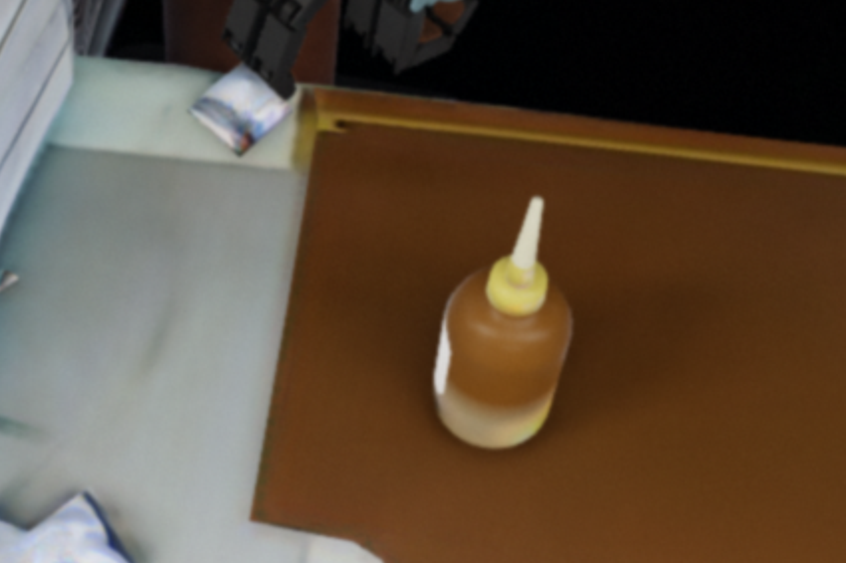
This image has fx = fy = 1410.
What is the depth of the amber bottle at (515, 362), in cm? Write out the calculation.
Real span: about 6.6 cm
Endpoints: (440, 344), (558, 373)
Span in pixels = sqrt((558 - 440)^2 + (373 - 344)^2) = 122 px
Depth = focal length * real span / span in pixels = 1410 * 6.6 / 122 = 76.3 cm
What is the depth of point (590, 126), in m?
0.969
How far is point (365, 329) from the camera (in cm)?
86.4
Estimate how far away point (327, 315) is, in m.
0.869
